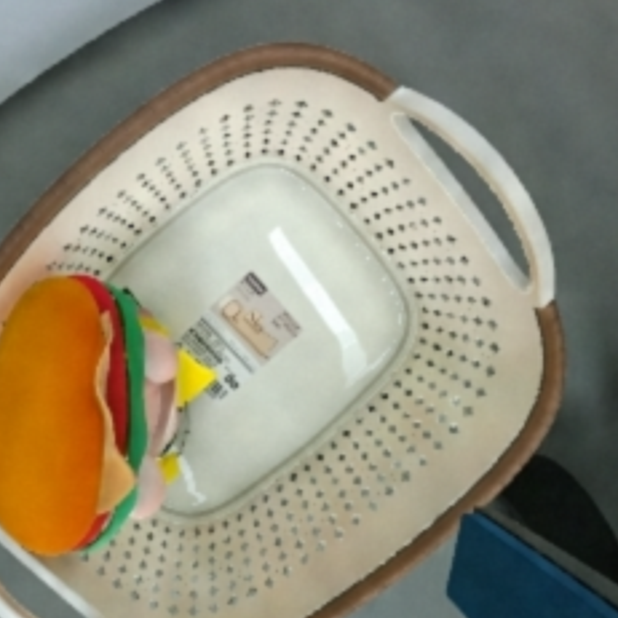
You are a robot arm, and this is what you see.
Of the cream laundry basket seen at (252, 274) and pixel (544, 450), the one in front from the camera's view is the cream laundry basket seen at (252, 274).
Between pixel (300, 215) and pixel (76, 407), the one lying at greater depth is pixel (300, 215).
Of pixel (394, 169) and pixel (116, 407), the one with the larger depth is pixel (394, 169).
From the viewpoint of this photo, pixel (552, 341) is 0.241 metres away.
The segment joining pixel (300, 215) and the cream laundry basket seen at (252, 274) has a length of 0.051 metres.
The distance separating pixel (587, 520) and pixel (394, 169) is roughly 0.223 metres.
